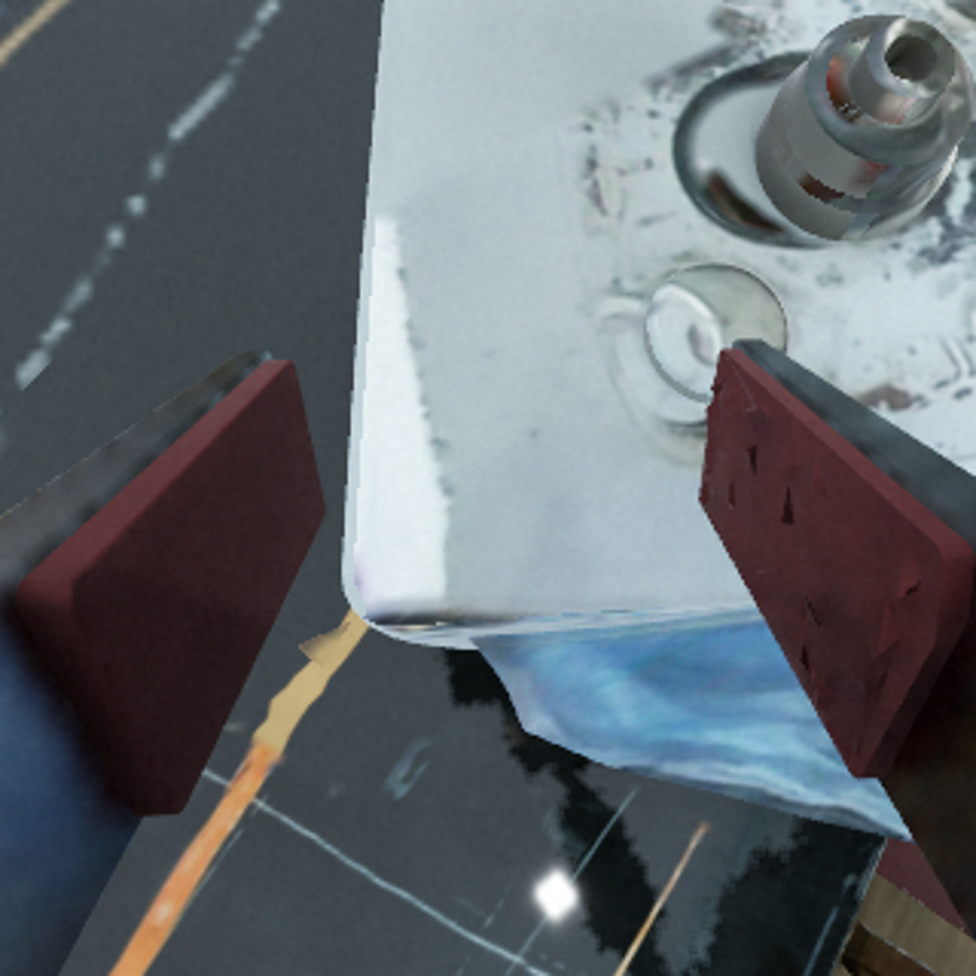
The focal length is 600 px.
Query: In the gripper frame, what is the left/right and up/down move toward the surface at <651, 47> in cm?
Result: right 3.5, up 5.2
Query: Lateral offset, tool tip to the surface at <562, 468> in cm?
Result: right 1.1
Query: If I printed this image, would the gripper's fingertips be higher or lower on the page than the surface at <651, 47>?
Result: lower
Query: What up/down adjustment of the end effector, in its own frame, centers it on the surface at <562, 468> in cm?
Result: down 2.6
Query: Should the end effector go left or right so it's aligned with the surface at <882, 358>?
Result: right
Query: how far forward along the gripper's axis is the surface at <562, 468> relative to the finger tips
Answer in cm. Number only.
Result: 4.0
